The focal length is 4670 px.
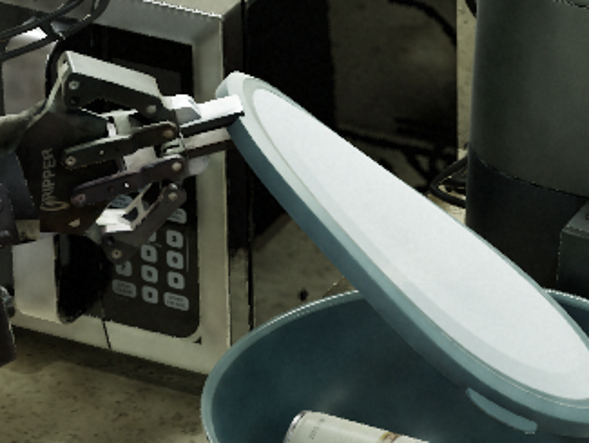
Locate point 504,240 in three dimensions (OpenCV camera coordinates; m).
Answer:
(0.132, 0.012, 2.933)

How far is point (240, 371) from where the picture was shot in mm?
2793

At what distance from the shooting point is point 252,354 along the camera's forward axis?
280.4 cm

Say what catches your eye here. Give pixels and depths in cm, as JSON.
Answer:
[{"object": "lid", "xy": [511, 364], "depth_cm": 262.6}]

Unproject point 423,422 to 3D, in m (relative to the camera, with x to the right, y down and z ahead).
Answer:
(0.079, 0.123, 2.866)

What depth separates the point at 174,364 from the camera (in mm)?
2975

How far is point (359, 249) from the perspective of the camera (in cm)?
257.8

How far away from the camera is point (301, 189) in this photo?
2.592m

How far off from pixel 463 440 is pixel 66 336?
0.296 meters

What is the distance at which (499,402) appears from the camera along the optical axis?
2600mm

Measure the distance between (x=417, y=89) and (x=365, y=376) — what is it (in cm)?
32.0

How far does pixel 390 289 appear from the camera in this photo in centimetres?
257.2

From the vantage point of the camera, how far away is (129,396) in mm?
2994
